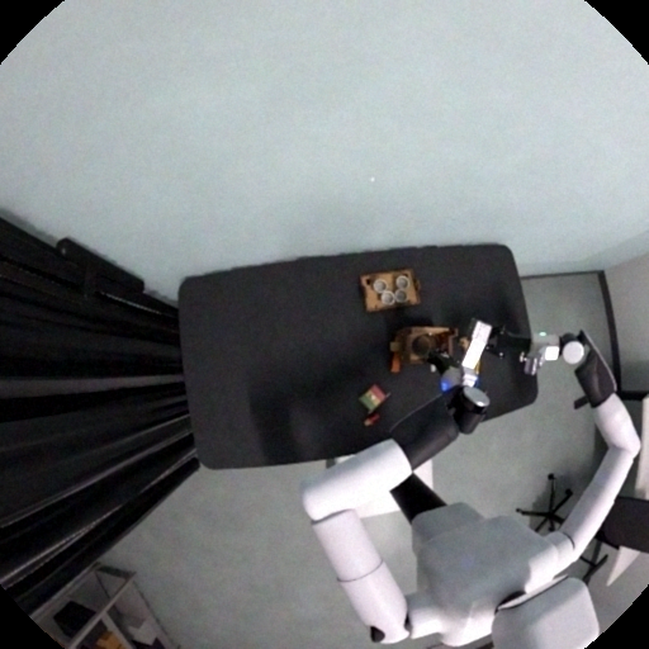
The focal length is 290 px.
- Work out how far the striped square board at (369, 402) is from the camera's viewpoint. I need it in cm. A rough figure will do. Just the number.
= 80
- For the log: distance between the striped square board at (369, 402) and the dark glass at (422, 345) in cm? A rough figure will do. Just the number.
= 23
- Report the depth value at the dark glass at (422, 345). I need it in cm. A rough figure will do. Just the number.
= 80
